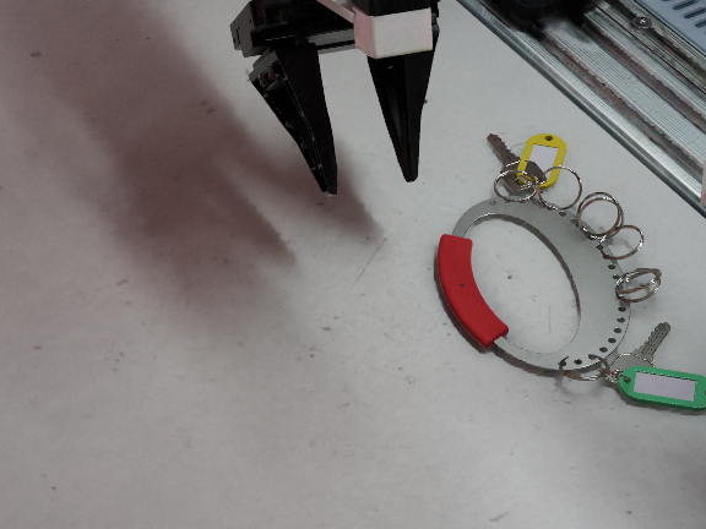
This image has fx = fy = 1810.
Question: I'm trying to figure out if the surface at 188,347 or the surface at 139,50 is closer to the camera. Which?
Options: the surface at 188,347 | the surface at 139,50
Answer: the surface at 188,347

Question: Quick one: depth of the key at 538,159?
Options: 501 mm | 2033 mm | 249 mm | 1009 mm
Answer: 1009 mm

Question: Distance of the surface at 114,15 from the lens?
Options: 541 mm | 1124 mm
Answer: 1124 mm

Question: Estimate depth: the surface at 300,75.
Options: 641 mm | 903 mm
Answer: 903 mm

